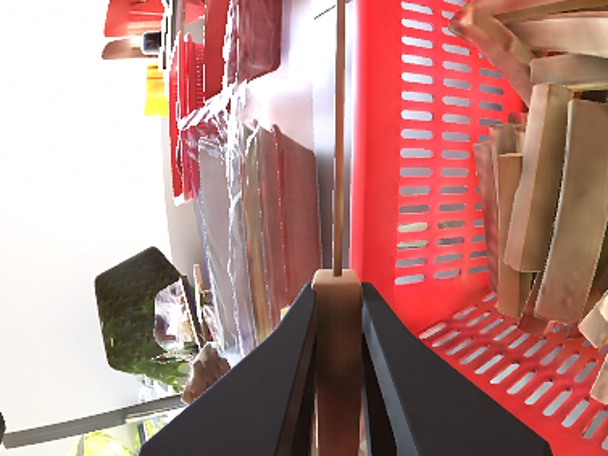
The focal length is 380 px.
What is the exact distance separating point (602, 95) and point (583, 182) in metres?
0.05

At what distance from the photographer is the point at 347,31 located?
0.37 meters

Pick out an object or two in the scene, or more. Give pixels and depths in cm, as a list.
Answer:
- brown rectangular block [344, 318]: 10.2 cm

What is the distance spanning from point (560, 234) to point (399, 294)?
0.10m

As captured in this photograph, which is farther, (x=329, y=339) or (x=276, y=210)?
(x=276, y=210)

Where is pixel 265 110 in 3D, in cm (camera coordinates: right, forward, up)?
(-6.6, 61.2, 19.4)

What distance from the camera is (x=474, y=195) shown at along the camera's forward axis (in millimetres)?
205

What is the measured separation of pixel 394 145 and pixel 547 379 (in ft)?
0.44

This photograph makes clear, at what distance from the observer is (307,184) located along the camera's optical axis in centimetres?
44.4

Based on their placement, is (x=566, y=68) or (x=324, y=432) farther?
(x=566, y=68)

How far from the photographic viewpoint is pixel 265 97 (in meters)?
0.61

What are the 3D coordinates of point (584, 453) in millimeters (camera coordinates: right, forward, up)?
(98, 92, -81)

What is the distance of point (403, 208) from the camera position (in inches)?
12.71

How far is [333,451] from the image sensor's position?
0.11 meters

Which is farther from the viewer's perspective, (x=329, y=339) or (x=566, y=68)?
(x=566, y=68)

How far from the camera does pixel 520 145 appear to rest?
170 mm

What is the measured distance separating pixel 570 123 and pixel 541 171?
0.082 ft

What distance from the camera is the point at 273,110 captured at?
57.9 centimetres
